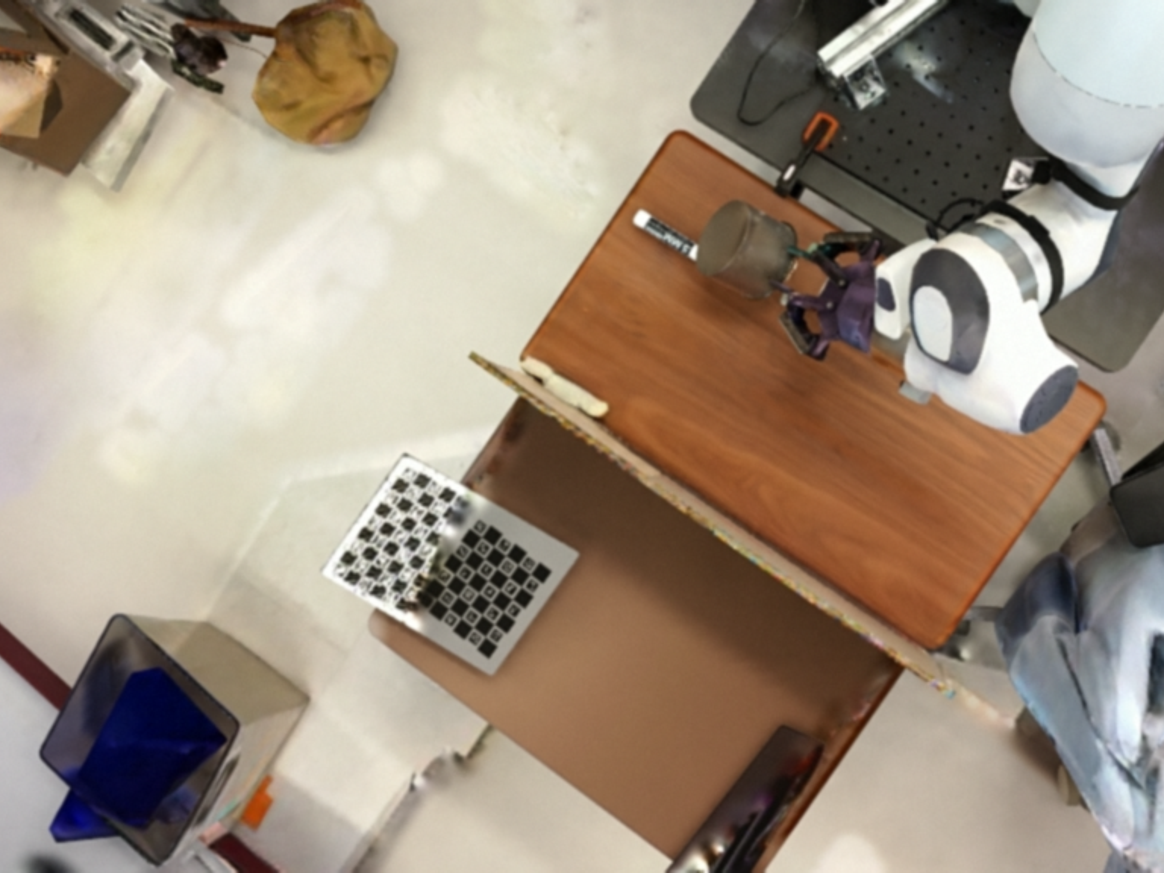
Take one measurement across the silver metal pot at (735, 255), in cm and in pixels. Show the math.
True size ≈ 8.8 cm
Edge pixels: (730, 287), (766, 214)
Size in pixels = sqrt((766 - 730)^2 + (287 - 214)^2) = 81 px
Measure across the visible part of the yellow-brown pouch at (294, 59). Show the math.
True size ≈ 24.7 cm
Edge pixels: (289, 13), (304, 143)
Size in pixels = sqrt((304 - 289)^2 + (143 - 13)^2) = 131 px
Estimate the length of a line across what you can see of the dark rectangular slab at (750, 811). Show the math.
True size ≈ 7.9 cm
Edge pixels: (726, 793), (777, 833)
Size in pixels = sqrt((777 - 726)^2 + (833 - 793)^2) = 65 px
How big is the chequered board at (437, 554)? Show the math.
True size ≈ 27.0 cm
Edge pixels: (362, 509), (536, 614)
Size in pixels = sqrt((536 - 362)^2 + (614 - 509)^2) = 203 px
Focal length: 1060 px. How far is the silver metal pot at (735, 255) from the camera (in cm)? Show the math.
Depth = focal length * true size / size in pixels = 1060 * 8.8 / 81 = 115.2 cm
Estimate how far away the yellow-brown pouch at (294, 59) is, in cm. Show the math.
Depth = focal length * true size / size in pixels = 1060 * 24.7 / 131 = 199.9 cm
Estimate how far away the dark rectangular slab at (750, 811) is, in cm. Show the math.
Depth = focal length * true size / size in pixels = 1060 * 7.9 / 65 = 128.8 cm
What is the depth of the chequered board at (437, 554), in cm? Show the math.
Depth = focal length * true size / size in pixels = 1060 * 27.0 / 203 = 141.0 cm
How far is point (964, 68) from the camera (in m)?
1.243
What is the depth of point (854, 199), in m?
1.265
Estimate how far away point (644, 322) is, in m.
1.272
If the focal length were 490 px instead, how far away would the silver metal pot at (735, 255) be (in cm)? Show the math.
Depth = focal length * true size / size in pixels = 490 * 8.8 / 81 = 53.2 cm
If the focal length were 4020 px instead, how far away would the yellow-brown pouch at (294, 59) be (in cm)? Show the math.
Depth = focal length * true size / size in pixels = 4020 * 24.7 / 131 = 758.0 cm
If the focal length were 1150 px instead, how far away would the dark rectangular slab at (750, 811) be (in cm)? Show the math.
Depth = focal length * true size / size in pixels = 1150 * 7.9 / 65 = 139.8 cm
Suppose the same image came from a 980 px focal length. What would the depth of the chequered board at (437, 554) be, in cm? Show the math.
Depth = focal length * true size / size in pixels = 980 * 27.0 / 203 = 130.3 cm
